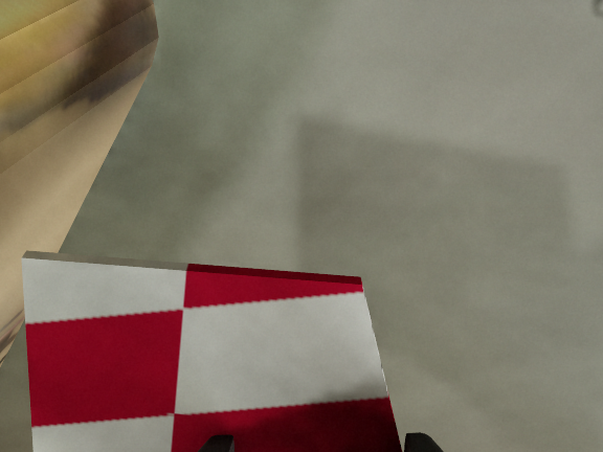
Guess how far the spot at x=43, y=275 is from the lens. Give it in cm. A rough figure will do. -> about 10 centimeters
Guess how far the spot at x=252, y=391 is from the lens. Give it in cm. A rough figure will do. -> about 11 centimeters
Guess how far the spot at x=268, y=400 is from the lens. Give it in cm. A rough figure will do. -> about 11 centimeters
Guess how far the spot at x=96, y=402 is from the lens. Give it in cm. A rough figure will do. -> about 11 centimeters
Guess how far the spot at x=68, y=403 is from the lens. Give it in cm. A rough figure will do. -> about 11 centimeters
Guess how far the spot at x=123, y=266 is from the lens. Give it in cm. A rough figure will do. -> about 10 centimeters
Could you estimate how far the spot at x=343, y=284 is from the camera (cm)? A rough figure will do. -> about 10 centimeters
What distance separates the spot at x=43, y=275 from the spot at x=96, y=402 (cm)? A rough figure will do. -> about 2 centimeters
